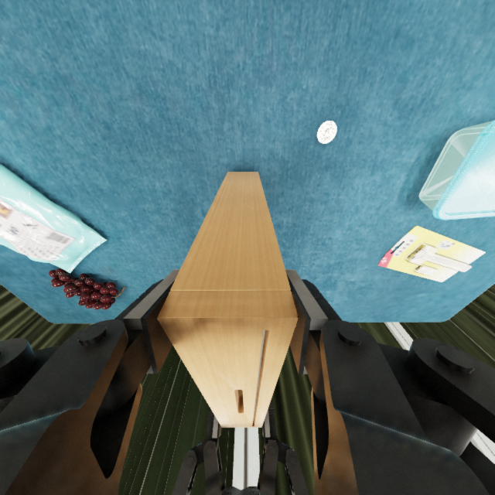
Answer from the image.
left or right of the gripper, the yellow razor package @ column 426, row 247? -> Right
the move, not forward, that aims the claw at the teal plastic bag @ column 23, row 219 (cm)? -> Left: 35.5 centimeters; up: 1.2 centimeters
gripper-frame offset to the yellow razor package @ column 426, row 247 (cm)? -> Right: 35.7 centimeters; down: 4.7 centimeters; forward: 23.0 centimeters
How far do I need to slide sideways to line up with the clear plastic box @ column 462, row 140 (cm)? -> Right: 28.2 centimeters
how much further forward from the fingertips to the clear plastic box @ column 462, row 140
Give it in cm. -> 16.7 centimeters
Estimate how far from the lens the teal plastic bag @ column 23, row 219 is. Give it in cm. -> 25.9 centimeters
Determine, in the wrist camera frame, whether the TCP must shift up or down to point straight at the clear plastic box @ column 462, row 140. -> Up
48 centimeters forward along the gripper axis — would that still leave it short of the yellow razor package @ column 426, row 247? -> No
